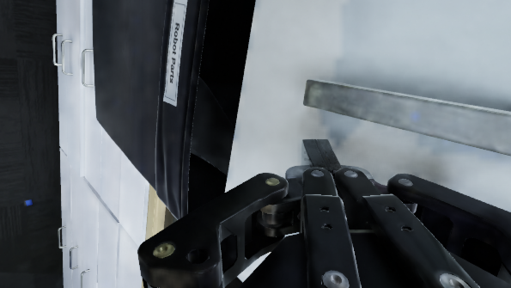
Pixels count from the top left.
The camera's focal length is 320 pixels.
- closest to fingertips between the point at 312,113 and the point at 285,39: the point at 312,113
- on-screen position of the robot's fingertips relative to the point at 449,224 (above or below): above
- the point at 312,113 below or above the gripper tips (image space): above
